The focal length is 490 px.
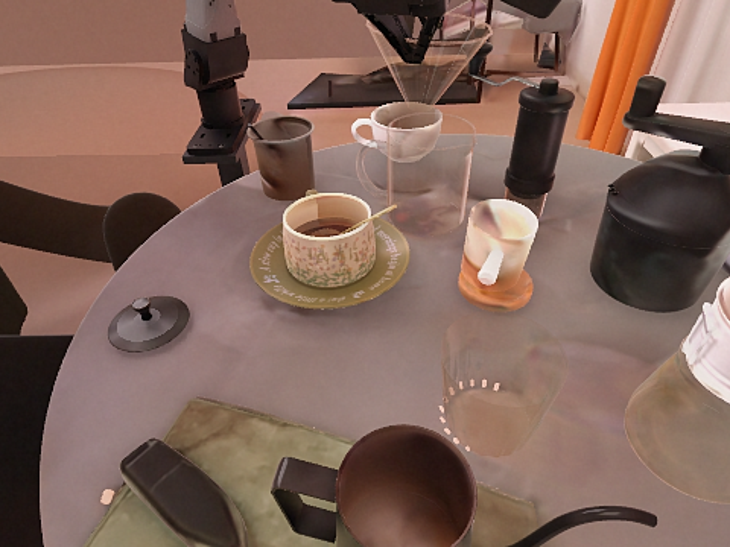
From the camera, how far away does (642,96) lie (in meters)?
0.423

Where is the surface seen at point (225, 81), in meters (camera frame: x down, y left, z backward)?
(-0.294, 0.213, -0.744)

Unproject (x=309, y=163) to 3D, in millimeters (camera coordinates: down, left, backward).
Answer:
(-142, 72, -627)

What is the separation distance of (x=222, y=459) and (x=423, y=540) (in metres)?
0.151

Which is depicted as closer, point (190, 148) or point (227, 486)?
point (227, 486)

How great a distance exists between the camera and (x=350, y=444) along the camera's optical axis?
359 millimetres

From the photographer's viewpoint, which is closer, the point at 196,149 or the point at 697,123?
the point at 697,123

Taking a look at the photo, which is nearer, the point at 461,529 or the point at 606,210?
the point at 461,529

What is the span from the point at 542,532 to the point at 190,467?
22.0cm

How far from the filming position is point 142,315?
453 mm

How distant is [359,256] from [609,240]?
23.6cm

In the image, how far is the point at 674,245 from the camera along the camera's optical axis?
0.410 metres

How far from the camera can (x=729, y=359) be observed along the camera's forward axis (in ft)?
0.902

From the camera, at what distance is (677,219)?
0.402 m

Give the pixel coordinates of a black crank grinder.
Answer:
(695, 222)

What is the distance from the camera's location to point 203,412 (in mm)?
383

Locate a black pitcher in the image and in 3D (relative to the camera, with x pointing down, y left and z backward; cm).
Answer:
(376,503), at (15.2, -0.7, -32.1)

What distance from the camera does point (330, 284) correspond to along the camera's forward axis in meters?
0.483

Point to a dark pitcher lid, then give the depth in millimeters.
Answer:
(155, 324), 455 millimeters

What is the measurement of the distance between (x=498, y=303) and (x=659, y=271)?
141mm
